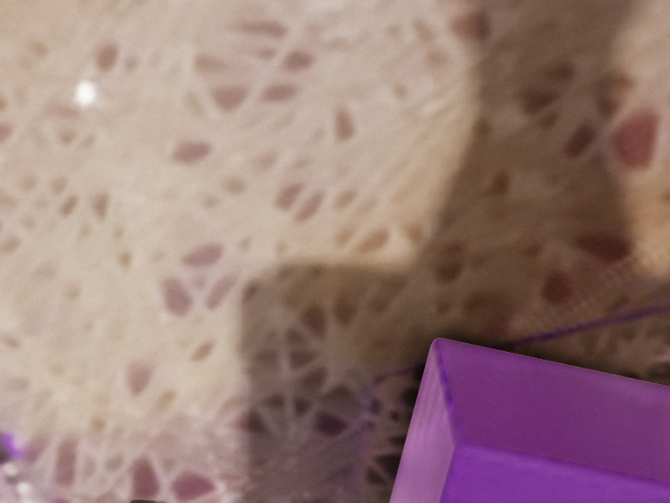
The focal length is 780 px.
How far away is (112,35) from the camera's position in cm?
14.9

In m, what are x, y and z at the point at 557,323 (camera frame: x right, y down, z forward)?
(0.046, 0.015, 0.162)

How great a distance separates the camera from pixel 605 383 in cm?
15.6

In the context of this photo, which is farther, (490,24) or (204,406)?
(204,406)

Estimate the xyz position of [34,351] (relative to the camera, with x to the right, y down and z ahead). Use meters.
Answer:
(-0.064, 0.021, 0.167)

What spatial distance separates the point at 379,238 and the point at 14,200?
74 mm

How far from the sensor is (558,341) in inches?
6.41

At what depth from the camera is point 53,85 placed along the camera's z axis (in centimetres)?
15.2

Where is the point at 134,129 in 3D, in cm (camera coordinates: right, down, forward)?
(-3.9, -2.4, 15.4)

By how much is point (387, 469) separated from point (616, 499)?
6.2cm

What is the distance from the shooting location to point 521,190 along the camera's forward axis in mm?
155

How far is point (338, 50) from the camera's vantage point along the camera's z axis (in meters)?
0.15

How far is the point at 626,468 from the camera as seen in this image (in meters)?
0.12

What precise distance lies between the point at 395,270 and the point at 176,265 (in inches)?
1.77

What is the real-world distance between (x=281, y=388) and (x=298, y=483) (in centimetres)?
2.3

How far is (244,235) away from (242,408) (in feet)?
0.13

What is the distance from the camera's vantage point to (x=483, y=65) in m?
0.15

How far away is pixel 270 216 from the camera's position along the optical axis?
15.8 centimetres

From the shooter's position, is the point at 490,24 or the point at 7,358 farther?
the point at 7,358

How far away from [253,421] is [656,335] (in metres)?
0.09
